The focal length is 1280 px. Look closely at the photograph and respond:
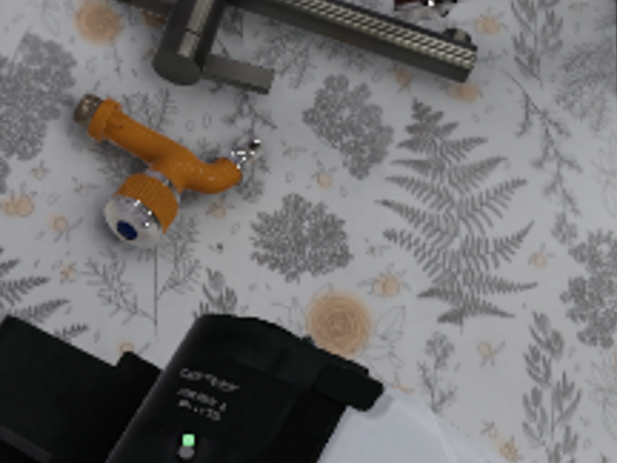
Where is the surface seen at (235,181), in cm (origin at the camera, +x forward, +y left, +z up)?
(78.4, 4.5, 3.0)

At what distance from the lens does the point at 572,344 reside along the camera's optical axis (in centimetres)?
80.1

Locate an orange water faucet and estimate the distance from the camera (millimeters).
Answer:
[107,121], 773 millimeters

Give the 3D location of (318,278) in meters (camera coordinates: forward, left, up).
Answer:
(0.784, -0.006, -0.029)

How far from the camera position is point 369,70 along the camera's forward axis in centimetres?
85.9

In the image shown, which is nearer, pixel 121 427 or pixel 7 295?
pixel 121 427

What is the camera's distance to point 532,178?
848 millimetres

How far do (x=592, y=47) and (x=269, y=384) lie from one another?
1.982ft

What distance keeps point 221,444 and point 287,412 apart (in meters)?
0.020

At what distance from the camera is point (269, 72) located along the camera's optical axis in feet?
2.658

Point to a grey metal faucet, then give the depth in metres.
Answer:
(175, 55), 0.795 metres

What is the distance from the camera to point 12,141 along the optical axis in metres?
0.781

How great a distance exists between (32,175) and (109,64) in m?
0.095

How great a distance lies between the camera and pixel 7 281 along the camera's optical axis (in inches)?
29.14

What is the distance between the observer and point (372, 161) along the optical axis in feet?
2.718

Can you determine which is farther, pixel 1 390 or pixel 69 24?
pixel 69 24

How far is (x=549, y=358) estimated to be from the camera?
2.603 feet

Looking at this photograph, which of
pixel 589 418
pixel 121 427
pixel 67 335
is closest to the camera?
pixel 121 427

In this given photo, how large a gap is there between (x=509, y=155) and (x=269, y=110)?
160 millimetres
